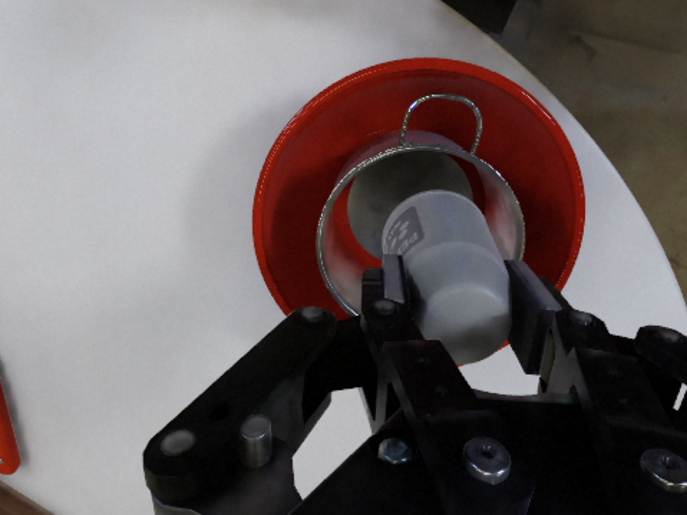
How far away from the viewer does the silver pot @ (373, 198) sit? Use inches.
11.1 inches
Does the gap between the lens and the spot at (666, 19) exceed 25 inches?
yes
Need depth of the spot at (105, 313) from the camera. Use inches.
12.8 inches
